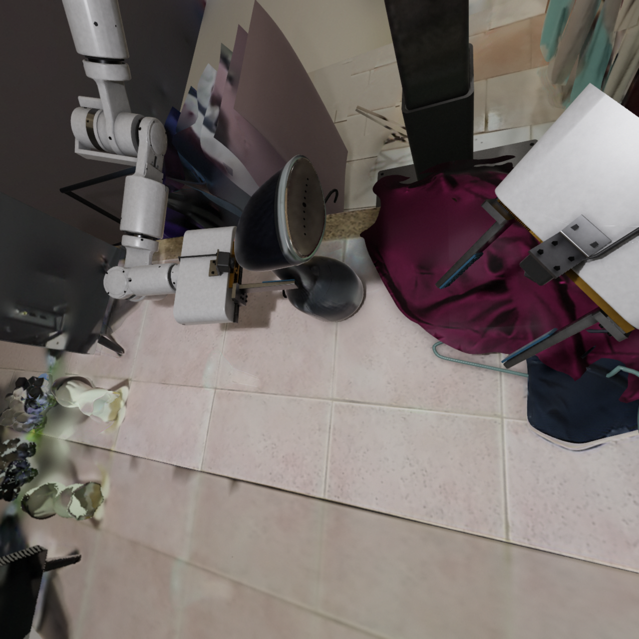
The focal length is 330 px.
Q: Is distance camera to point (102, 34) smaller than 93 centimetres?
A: Yes
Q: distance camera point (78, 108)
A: 57.5 centimetres
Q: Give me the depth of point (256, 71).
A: 100.5 centimetres
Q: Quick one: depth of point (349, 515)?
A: 47.9 centimetres
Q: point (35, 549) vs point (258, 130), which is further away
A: Point (258, 130)
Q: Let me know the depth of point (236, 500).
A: 50.2 centimetres
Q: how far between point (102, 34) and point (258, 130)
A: 55.4 centimetres
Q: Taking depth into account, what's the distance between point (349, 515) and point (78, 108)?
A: 80.8 centimetres
